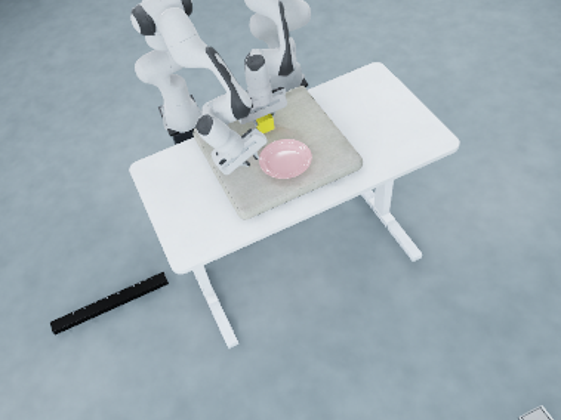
What distance separates the pink plate near [295, 153] from the camera?
=> About 213 cm.
How far off is pixel [461, 93] from whoever took this picture?
=> About 335 cm.
Which one is more in the foreground, pixel [444, 293] or pixel [24, 161]?
=> Pixel [444, 293].
the depth at pixel [505, 402]?
=> About 227 cm.
Under 100 cm from the camera, pixel [187, 404]? Answer yes or no.
=> No.
What is the distance between the camera and pixel [256, 318]?
=> About 257 cm.
How much is the distance from the pink plate near [295, 153] to pixel [461, 93]?
=> About 164 cm.
What distance is pixel [5, 323] from the camera at?
=> About 266 cm.
